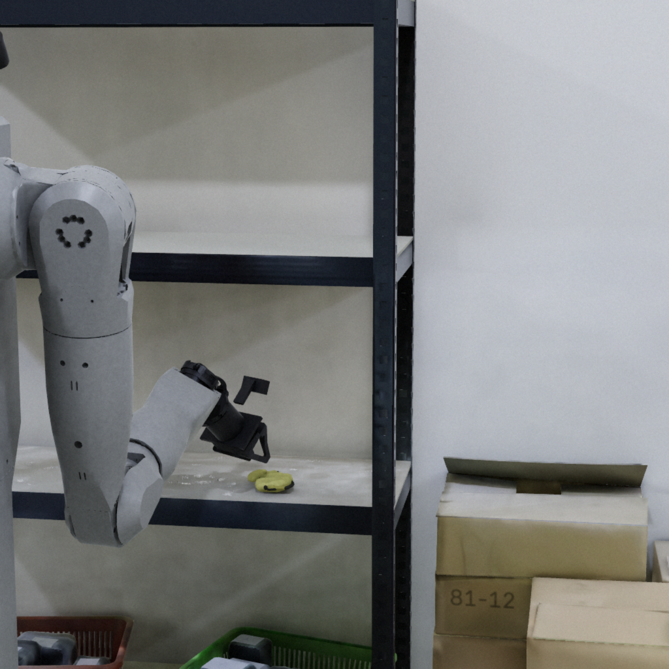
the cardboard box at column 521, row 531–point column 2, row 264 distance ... 1.1 m.
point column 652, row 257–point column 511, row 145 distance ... 0.3 m.
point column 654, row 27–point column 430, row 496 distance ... 0.9 m.
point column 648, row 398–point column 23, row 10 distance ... 1.3 m.
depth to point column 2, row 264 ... 1.9 m.
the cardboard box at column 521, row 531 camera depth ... 2.6 m.
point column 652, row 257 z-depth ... 2.7 m.
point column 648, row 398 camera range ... 2.8 m.
